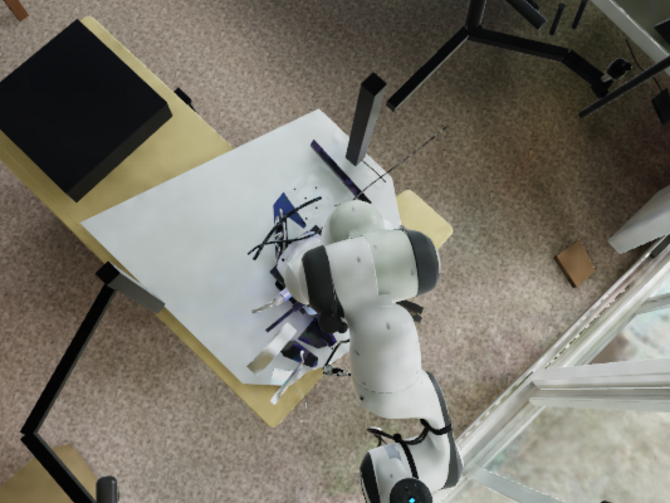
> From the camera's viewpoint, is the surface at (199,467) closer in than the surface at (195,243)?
No.
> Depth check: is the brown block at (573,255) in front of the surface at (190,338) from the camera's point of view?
No.
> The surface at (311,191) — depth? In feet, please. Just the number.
5.8
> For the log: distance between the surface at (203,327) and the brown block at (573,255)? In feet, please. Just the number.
4.9
